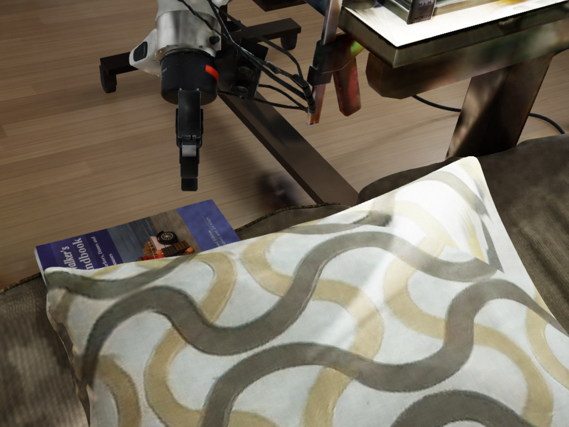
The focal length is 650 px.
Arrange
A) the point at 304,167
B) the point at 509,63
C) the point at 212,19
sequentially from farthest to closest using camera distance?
the point at 304,167
the point at 509,63
the point at 212,19

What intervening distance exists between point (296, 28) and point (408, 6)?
1.314 meters

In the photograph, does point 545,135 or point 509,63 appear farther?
point 545,135

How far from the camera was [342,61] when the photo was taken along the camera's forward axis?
2.823 feet

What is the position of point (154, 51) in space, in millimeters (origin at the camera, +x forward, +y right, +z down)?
(866, -172, -214)

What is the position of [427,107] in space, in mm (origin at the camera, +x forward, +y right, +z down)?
(1985, 432, -321)

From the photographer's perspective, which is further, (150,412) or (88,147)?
(88,147)

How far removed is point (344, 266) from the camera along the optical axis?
544 mm

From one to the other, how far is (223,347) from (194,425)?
0.063 m

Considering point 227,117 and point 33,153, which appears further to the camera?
point 227,117

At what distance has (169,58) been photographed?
0.849 metres

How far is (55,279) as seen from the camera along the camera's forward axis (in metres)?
0.607

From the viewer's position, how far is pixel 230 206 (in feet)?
5.262

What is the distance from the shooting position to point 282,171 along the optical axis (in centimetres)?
171.5

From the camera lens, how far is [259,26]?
2054mm

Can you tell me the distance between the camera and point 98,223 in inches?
60.16

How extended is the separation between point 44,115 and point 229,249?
4.641ft

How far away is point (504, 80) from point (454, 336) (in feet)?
1.912

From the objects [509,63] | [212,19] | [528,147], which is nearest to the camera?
[212,19]

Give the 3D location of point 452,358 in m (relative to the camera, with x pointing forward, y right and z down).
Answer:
(0.482, 0.124, 0.106)

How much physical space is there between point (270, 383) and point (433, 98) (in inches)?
66.01

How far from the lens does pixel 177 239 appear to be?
0.822m

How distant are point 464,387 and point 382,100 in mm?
1607
